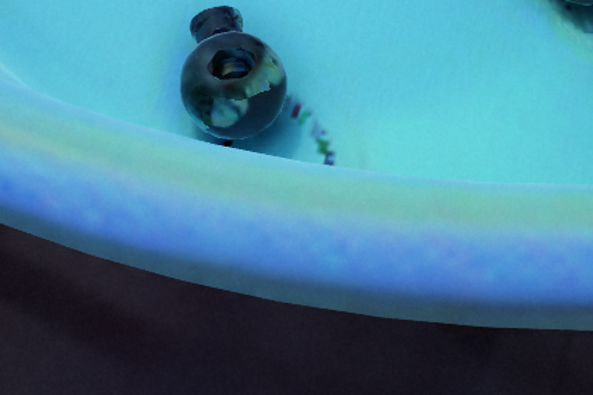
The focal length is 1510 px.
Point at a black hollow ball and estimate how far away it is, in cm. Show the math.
Position in the image: (219, 36)
Edge pixels: (196, 44), (269, 125)
Apparent size = sqrt((269 - 196)^2 + (125 - 44)^2) = 109 px
Actual size ≈ 1.8 cm
Depth = focal length * actual size / apparent size = 1510 * 1.8 / 109 = 24.9 cm
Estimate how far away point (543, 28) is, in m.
0.27
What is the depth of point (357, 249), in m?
0.15
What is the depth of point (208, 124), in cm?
25.1
